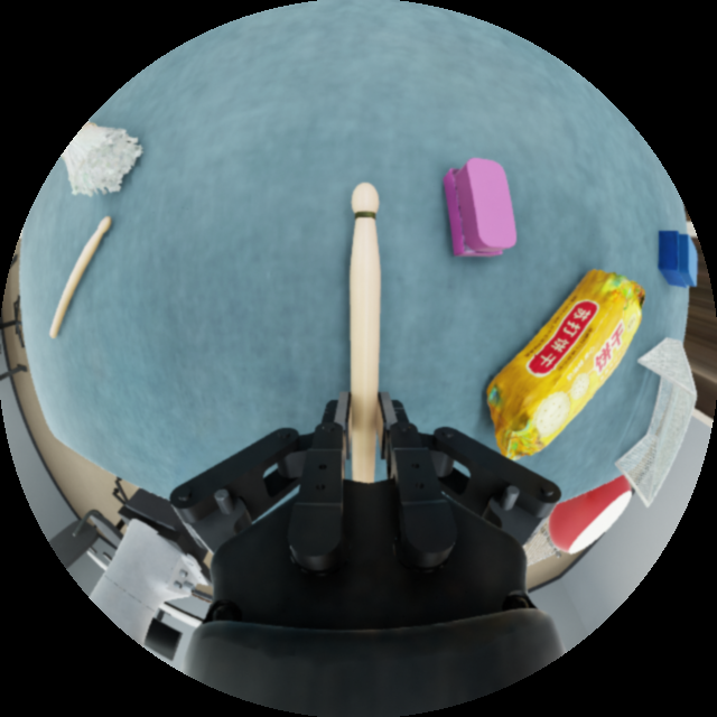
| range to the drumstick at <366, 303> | 11.8 cm. |
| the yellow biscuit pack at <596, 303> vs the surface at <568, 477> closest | The yellow biscuit pack at <596, 303>. |
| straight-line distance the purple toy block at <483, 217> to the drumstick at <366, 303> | 8.7 cm. |
